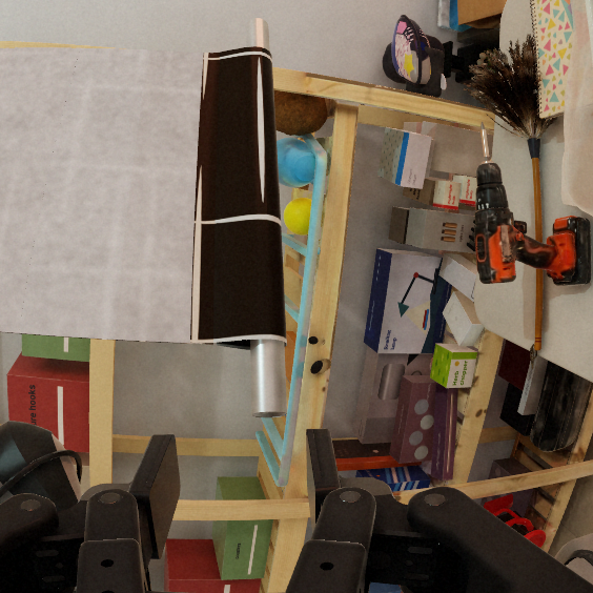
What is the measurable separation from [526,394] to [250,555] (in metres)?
0.928

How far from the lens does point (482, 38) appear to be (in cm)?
133.3

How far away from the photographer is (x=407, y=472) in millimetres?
1513

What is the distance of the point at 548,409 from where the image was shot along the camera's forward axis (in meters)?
1.455

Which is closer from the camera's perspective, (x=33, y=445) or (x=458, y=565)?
(x=458, y=565)

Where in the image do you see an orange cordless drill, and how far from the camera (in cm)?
(573,262), 81.7 cm

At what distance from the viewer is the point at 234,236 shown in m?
0.182

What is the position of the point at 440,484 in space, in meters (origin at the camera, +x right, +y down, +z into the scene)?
(0.410, 0.538, 1.437)

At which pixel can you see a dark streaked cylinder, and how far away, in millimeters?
(555,401), 1428 millimeters

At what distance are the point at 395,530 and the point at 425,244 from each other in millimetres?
1234

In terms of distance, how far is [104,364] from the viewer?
107.4 centimetres

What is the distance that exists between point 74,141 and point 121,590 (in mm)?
164

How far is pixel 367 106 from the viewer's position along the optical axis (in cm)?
138.1

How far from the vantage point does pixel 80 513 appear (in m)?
0.116

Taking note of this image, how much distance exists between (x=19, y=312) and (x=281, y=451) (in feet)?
3.546

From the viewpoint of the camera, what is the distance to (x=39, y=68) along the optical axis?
19.8 cm

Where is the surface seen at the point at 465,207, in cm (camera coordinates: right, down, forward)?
(44.7, -22.7, 135.4)

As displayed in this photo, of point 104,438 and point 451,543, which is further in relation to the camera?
point 104,438

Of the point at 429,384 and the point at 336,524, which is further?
the point at 429,384
